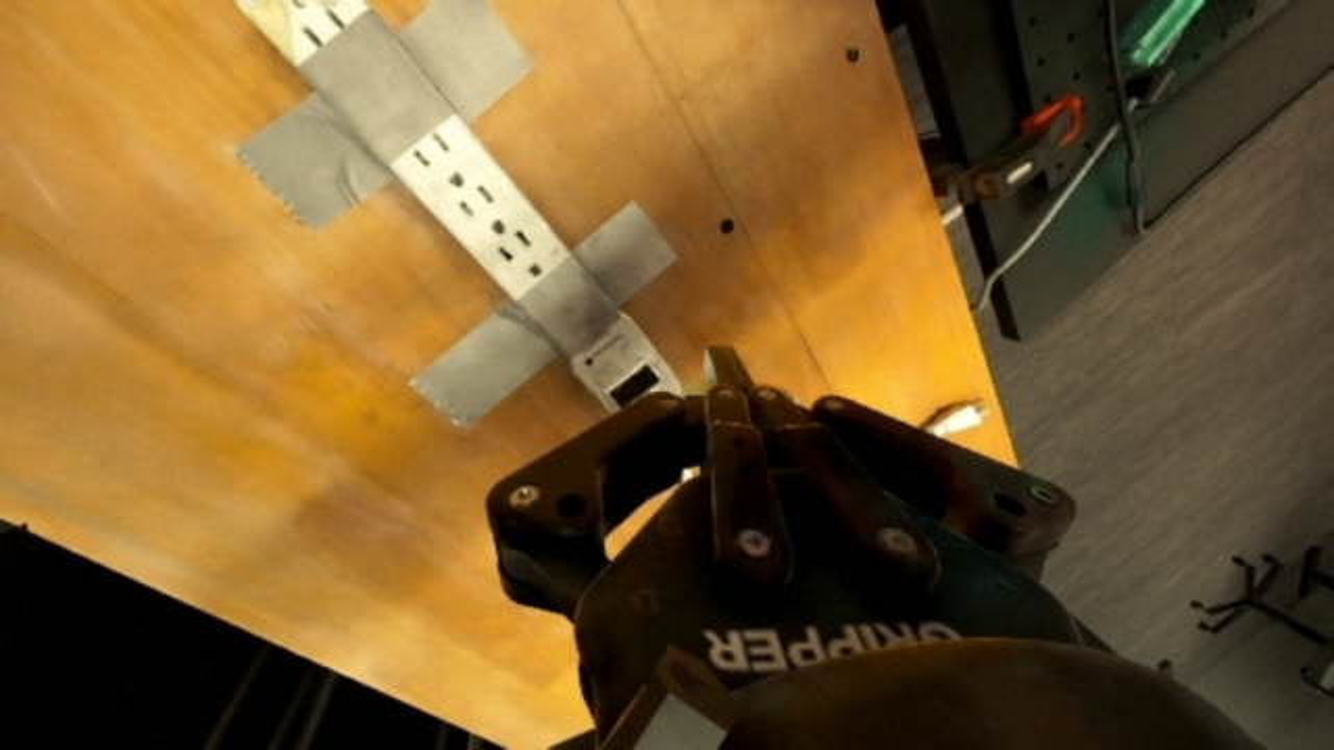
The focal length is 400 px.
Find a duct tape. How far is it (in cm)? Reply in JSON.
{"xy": [311, 144], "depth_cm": 20.8}
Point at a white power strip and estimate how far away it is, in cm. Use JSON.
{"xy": [478, 223], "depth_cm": 21.5}
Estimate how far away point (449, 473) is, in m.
0.287
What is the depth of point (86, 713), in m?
0.231
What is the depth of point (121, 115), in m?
0.188
